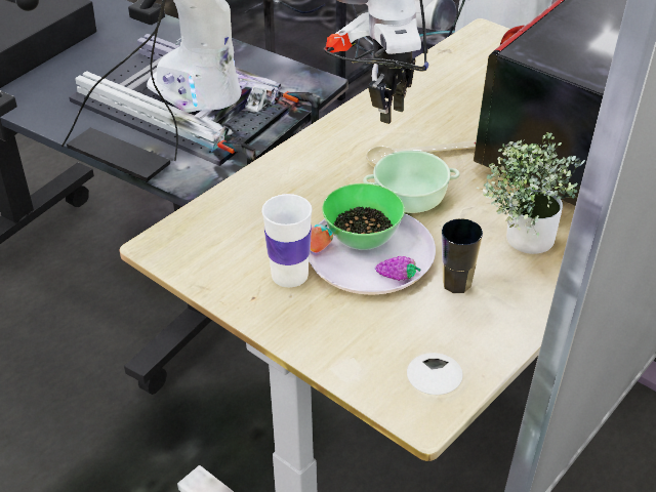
Operator: What's the z-distance of the white cup at (279, 237) from the camera? I need it in m. Round it.
Robot: 1.8
Operator: What's the z-distance of the bright green bowl at (339, 201) from the camera? I need it in m. Round it.
Robot: 2.0
Operator: Estimate the real-world distance between the green plant at (527, 229) and the bright green bowl at (339, 201). I need it in m. Round it.
Robot: 0.4
Operator: distance from camera to the purple toy at (403, 269)? I need it in m. Round it.
Robot: 1.9
Operator: What is the distance between point (329, 177) and the black cup at (455, 252), measured point to point? I need it in m. Round it.
Robot: 0.4
Operator: farther from camera: point (182, 391) or the black cup at (455, 252)?
Robot: point (182, 391)
Operator: Distance of the purple toy at (403, 269) relative to point (363, 97)? I need it in m. Round it.
Robot: 0.6
